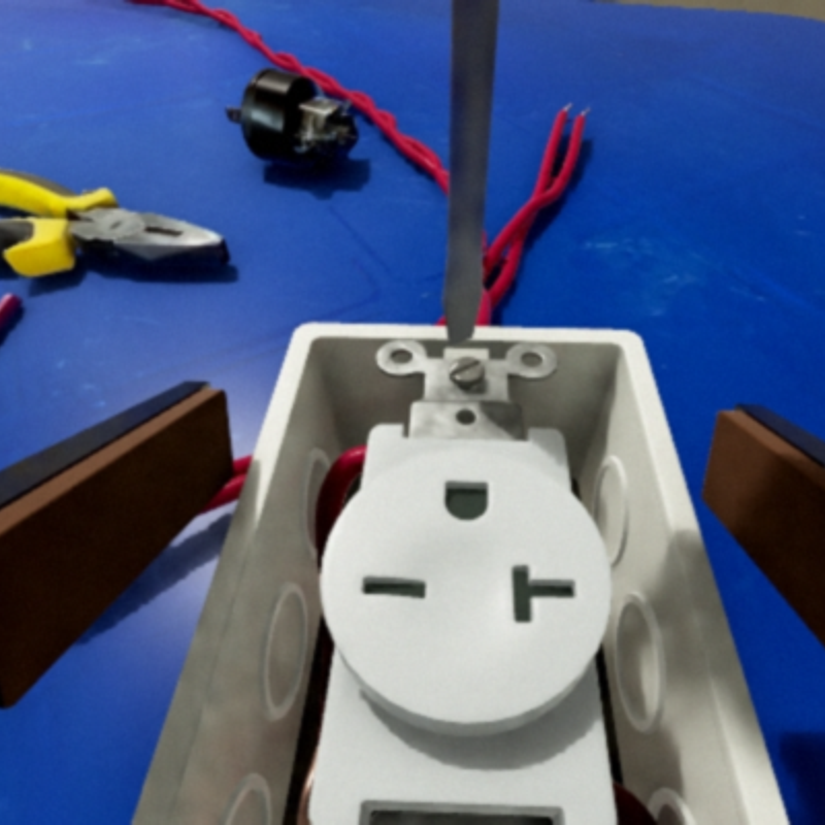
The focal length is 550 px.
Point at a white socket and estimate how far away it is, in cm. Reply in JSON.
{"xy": [473, 541], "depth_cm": 6.8}
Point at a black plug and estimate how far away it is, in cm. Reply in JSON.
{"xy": [302, 135], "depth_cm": 23.4}
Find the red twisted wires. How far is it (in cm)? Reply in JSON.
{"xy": [520, 229], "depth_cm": 21.0}
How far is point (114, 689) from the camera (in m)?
0.107
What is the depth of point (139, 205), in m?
0.230
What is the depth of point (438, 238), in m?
0.214
